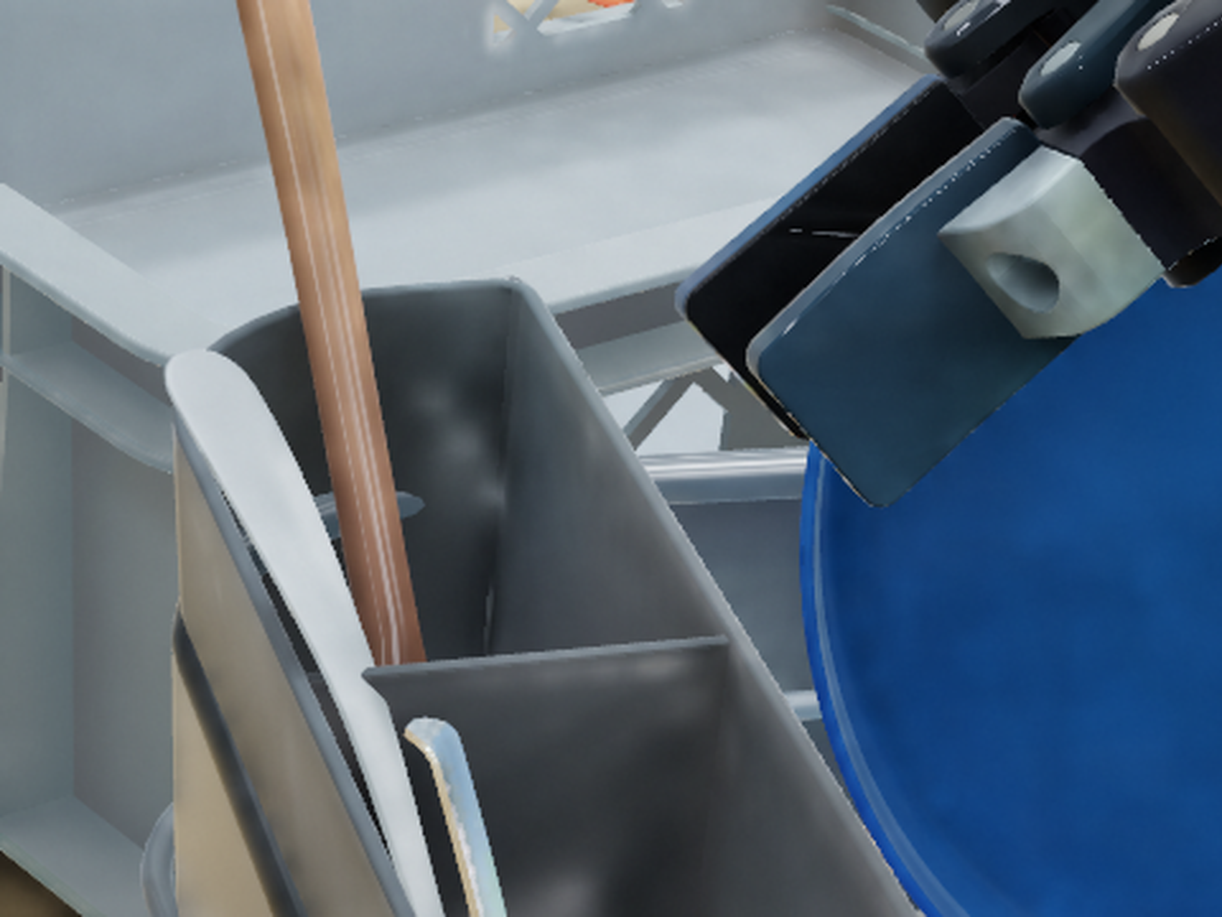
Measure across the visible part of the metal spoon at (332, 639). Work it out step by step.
Physical size ≈ 6.8 cm
Edges: (194, 349), (422, 828)
Size in the image = √((422 - 194)² + (828 - 349)²) = 530 px
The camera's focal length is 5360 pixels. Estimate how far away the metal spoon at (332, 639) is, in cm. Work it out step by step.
Distance from the camera = focal length · physical size / size in the image = 5360 · 6.8 / 530 = 68.8 cm
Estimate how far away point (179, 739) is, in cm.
74.5
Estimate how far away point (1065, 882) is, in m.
0.804
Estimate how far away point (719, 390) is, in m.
0.920
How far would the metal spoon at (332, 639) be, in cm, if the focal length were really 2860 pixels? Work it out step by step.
Distance from the camera = focal length · physical size / size in the image = 2860 · 6.8 / 530 = 36.7 cm
